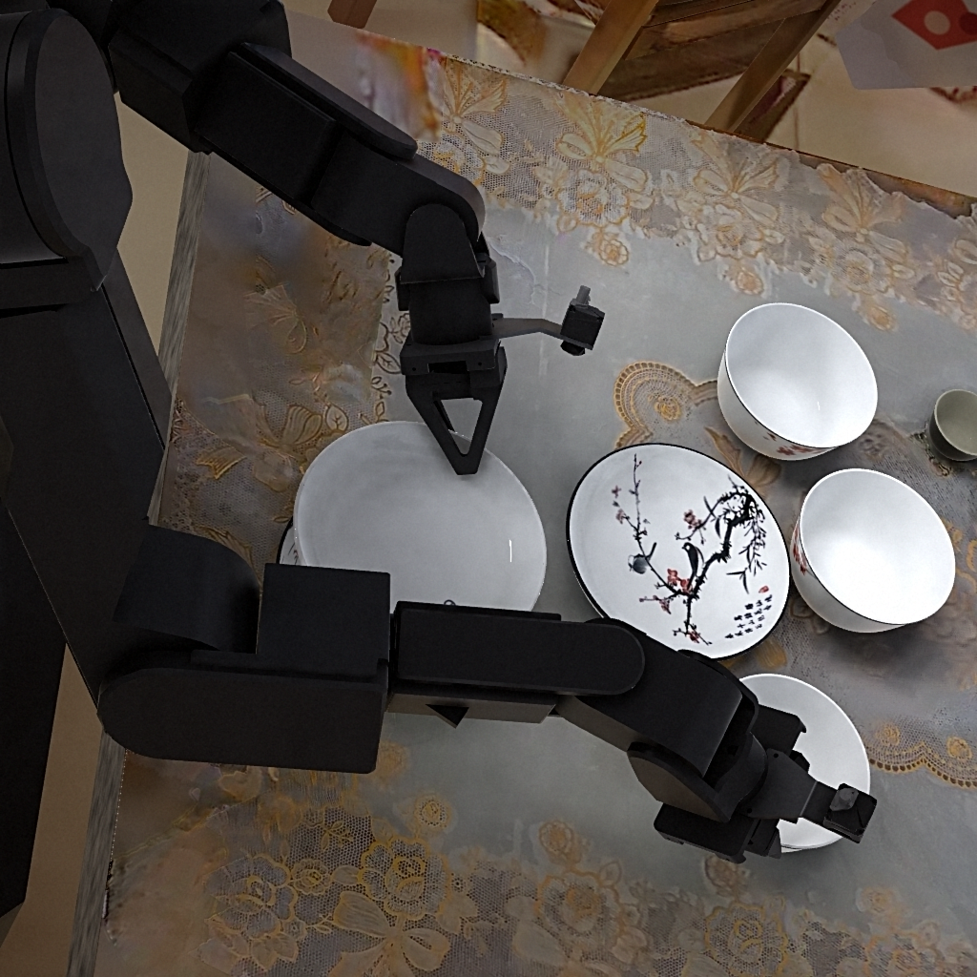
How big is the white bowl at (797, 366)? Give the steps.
Actual size ≈ 13.2 cm
Edge pixels: (720, 364), (876, 404)
Apparent size = √((876 - 720)² + (404 - 364)²) = 161 px
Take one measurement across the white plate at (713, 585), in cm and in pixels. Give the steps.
Actual size ≈ 18.1 cm
Edge pixels: (570, 497), (789, 597)
Apparent size = √((789 - 570)² + (597 - 497)²) = 241 px
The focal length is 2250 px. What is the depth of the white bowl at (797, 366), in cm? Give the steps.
Distance = focal length × actual size / apparent size = 2250 × 13.2 / 161 = 184.5 cm
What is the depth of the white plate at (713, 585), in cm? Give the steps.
Distance = focal length × actual size / apparent size = 2250 × 18.1 / 241 = 169.0 cm
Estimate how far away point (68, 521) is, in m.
1.23
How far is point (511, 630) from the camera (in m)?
1.34
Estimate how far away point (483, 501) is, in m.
1.60
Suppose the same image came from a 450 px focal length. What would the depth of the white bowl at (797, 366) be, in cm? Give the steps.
Distance = focal length × actual size / apparent size = 450 × 13.2 / 161 = 36.9 cm
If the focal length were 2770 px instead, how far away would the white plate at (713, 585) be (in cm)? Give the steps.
Distance = focal length × actual size / apparent size = 2770 × 18.1 / 241 = 208.0 cm
